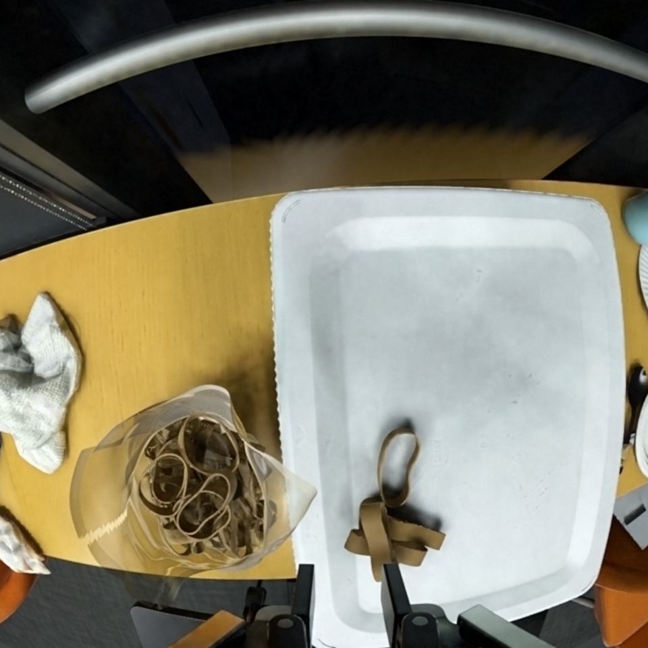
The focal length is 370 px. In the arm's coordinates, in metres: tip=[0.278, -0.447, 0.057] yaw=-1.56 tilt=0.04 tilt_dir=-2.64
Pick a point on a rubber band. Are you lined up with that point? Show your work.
Rubber band: at (379, 552)
Where the gripper would land: (340, 498)
Offset right in the image: about 0.022 m
Offset up in the image: about -0.022 m
Image right, in the arm's axes = (cos(yaw), sin(yaw)) = (cos(-1.56), sin(-1.56)) = (0.011, -1.000)
Image up, in the arm's axes = (-sin(yaw), cos(yaw)) = (1.000, 0.011)
Move = offset right * image right + offset up * image up = 0.022 * (0.011, -1.000) + (-0.022) * (1.000, 0.011) = (-0.022, -0.022) m
Target = tip + move = (0.278, -0.447) + (-0.022, -0.022) = (0.256, -0.469) m
Distance to move = sqrt((-0.022)^2 + (-0.022)^2) = 0.031 m
Lined up (within 0.02 m)? 0.031 >= 0.02, so no
